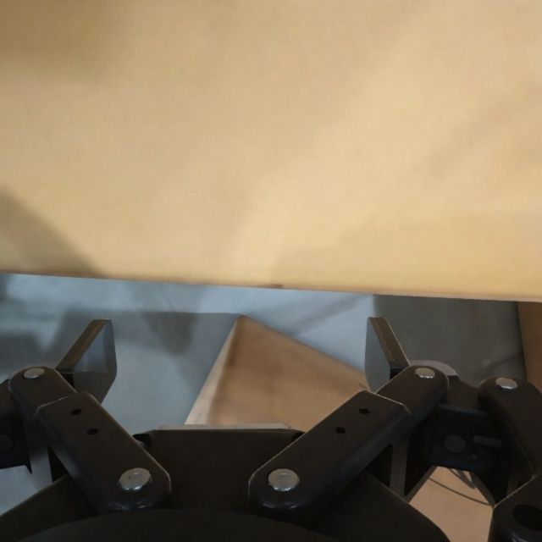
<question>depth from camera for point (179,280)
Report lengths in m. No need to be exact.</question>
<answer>I'd estimate 0.23 m.</answer>
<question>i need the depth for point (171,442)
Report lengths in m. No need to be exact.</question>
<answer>About 0.11 m from the camera.</answer>
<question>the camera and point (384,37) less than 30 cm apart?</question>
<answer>Yes.</answer>
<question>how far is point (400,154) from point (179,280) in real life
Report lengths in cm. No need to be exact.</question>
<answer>~11 cm</answer>
